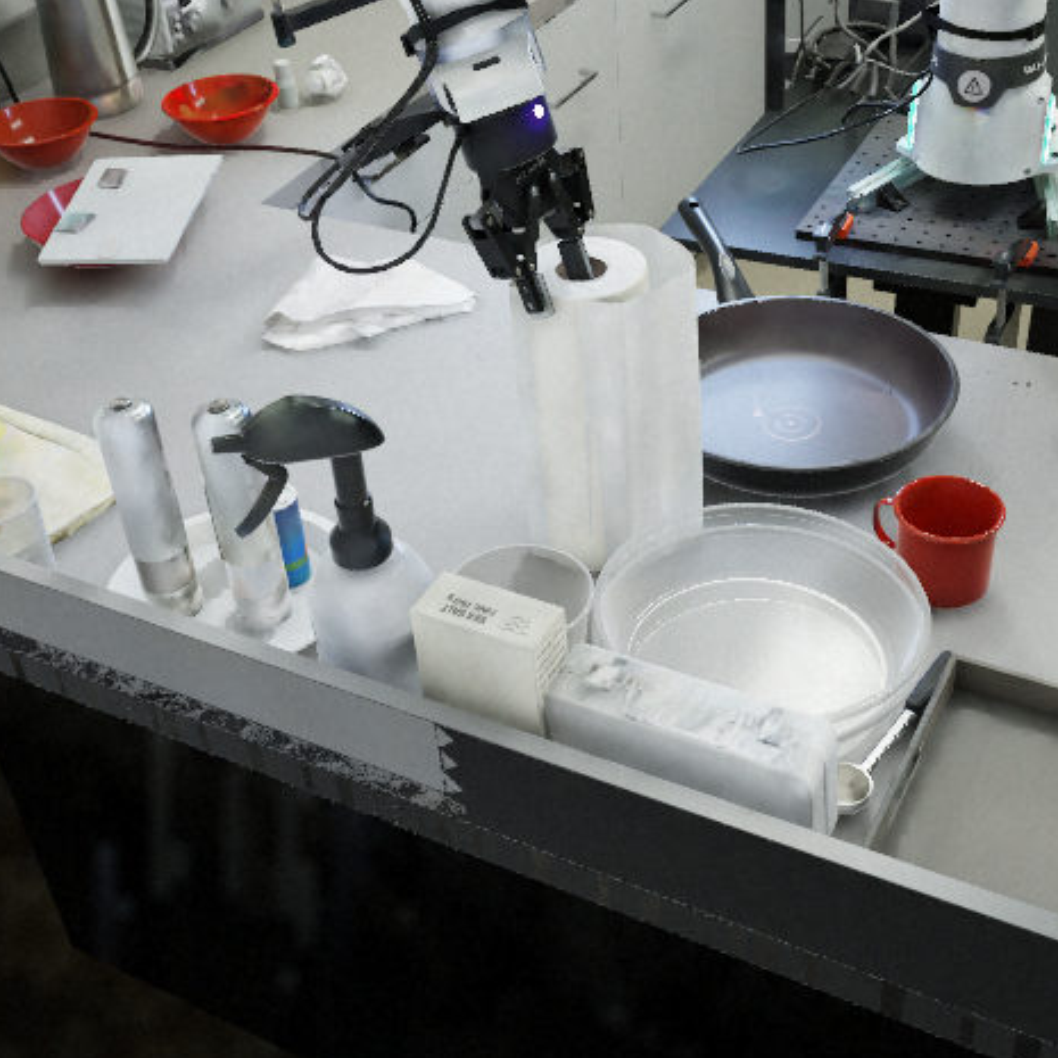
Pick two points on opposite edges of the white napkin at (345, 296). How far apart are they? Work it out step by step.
Real size ≈ 20.5 cm
Edge pixels: (270, 313), (443, 276)
Size in pixels = √((443 - 270)² + (313 - 276)²) = 177 px
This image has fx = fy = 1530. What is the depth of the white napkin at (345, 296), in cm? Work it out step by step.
Distance = focal length · real size / size in pixels = 1530 · 20.5 / 177 = 177.2 cm
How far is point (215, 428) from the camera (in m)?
1.21
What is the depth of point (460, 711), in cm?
109.9
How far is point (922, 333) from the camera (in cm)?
153.4
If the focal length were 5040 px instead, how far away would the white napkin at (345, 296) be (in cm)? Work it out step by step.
Distance = focal length · real size / size in pixels = 5040 · 20.5 / 177 = 583.7 cm
